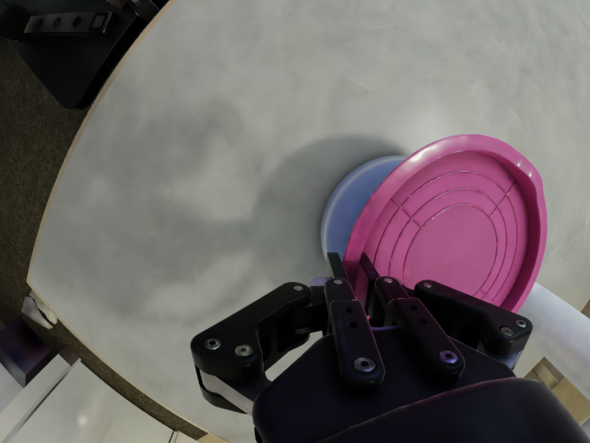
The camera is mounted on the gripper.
measured depth of the point at (402, 334):
88 mm
depth to the point at (281, 128):
246 mm
distance camera to the point at (245, 316):
95 mm
range the point at (342, 334) to the point at (84, 377):
1988 mm
the point at (84, 377) compared to the point at (212, 5), nearer:
the point at (212, 5)
